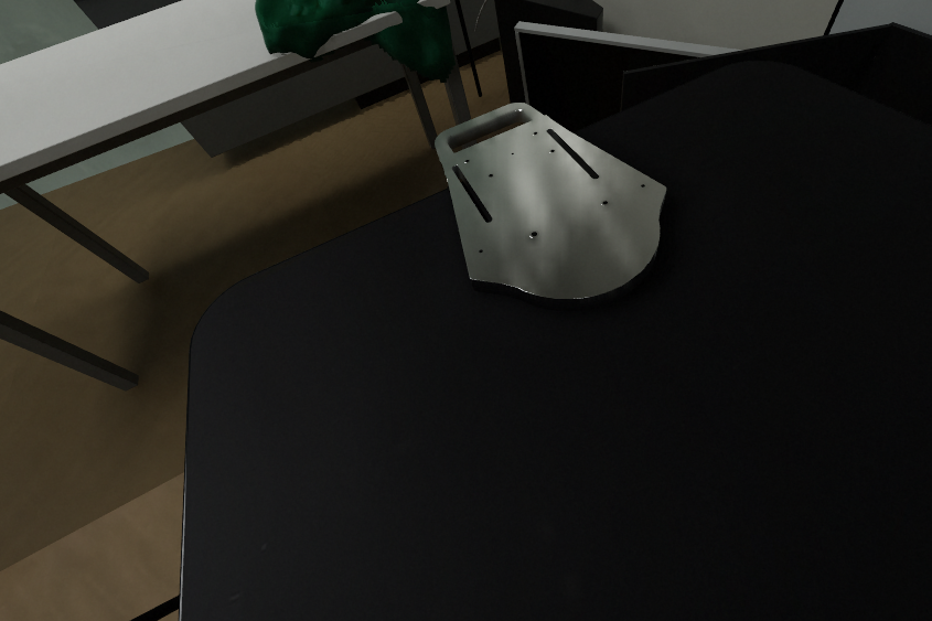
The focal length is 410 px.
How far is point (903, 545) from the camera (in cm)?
21.1
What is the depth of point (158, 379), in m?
1.269
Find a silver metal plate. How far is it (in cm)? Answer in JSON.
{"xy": [552, 201], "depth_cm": 37.7}
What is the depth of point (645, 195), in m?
0.362
